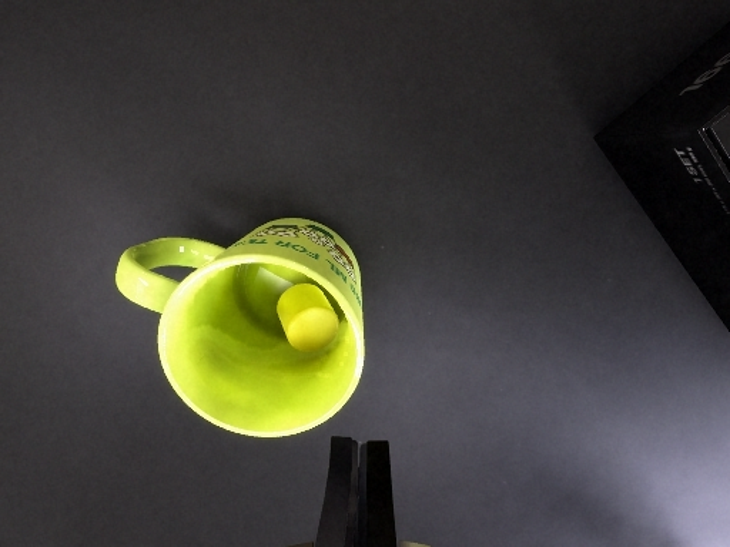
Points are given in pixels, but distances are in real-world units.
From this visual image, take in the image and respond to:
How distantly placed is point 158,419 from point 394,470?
179 mm

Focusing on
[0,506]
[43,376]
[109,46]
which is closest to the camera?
[109,46]

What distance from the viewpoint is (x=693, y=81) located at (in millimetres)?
193

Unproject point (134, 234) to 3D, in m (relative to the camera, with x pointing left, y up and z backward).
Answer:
(0.144, 0.024, -0.244)

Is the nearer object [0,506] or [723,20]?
[723,20]

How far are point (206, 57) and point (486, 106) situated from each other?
160mm

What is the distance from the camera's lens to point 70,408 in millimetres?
280

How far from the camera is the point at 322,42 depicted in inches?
8.43

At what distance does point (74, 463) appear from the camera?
29.4 cm

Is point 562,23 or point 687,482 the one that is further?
point 687,482

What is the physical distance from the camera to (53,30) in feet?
0.690

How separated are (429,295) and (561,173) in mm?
109

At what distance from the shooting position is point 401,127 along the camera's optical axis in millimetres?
228

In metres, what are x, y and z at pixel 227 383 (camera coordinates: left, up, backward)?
(0.067, -0.054, -0.191)

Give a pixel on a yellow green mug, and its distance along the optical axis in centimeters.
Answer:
[267, 385], 20.4 centimeters

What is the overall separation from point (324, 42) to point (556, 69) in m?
0.131

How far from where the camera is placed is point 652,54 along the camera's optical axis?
21.9 cm

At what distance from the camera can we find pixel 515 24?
213mm
